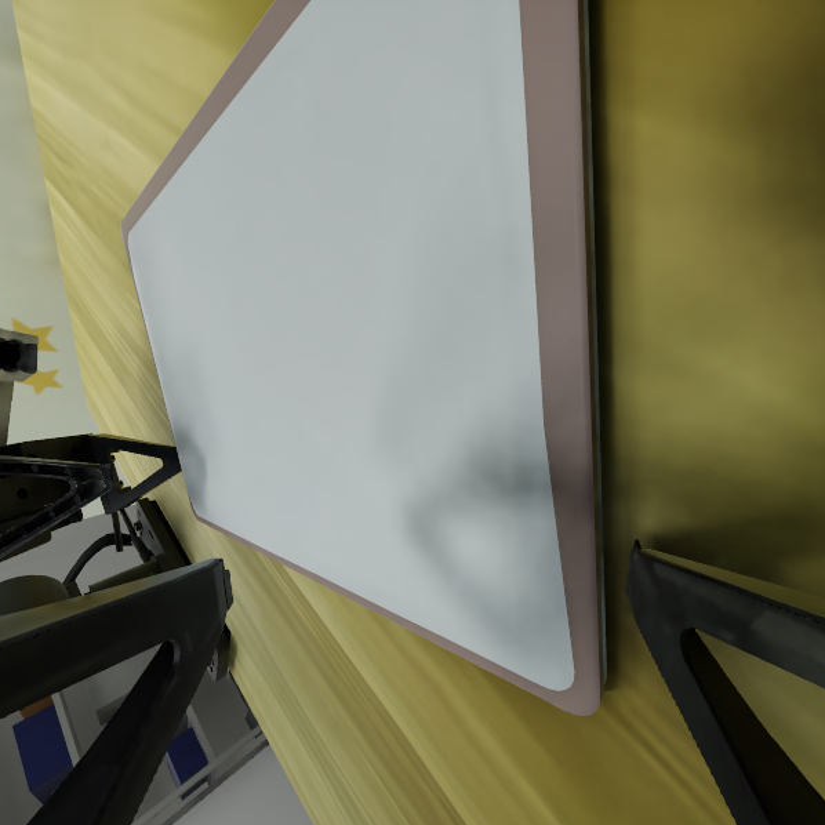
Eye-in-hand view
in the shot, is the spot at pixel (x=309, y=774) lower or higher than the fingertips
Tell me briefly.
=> The spot at pixel (x=309, y=774) is lower in the shot.
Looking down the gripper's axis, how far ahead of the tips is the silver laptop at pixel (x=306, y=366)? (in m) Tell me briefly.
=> The silver laptop: 0.069 m.
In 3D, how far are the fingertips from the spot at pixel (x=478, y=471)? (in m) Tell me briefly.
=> That's about 0.030 m.
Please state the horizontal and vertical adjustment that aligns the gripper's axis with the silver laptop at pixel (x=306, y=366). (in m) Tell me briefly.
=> You'd move 0.046 m left and 0.042 m up.
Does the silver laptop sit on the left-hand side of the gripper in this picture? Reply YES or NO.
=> YES
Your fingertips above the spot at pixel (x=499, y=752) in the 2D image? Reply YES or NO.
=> YES.
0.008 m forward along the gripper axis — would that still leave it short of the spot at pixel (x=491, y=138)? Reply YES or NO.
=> YES
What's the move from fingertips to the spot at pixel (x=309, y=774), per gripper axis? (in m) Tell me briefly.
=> Approximately 0.093 m left, 0.273 m down and 0.138 m forward.
